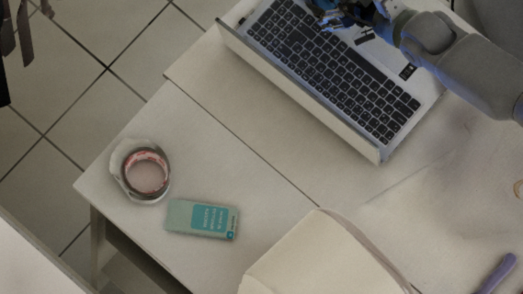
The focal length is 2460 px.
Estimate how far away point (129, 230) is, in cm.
440.1
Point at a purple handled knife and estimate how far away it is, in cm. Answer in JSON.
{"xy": [490, 282], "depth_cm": 437.1}
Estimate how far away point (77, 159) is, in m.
5.232
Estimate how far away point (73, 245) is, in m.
5.178
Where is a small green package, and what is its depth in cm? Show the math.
Position in the image: (226, 223)
Edge pixels: (166, 214), (236, 223)
Size in the image = sqrt((236 - 166)^2 + (223 - 214)^2) = 71 px
Actual size: about 12.6 cm
Depth = focal length * actual size / size in the image = 2460 * 12.6 / 71 = 436.6 cm
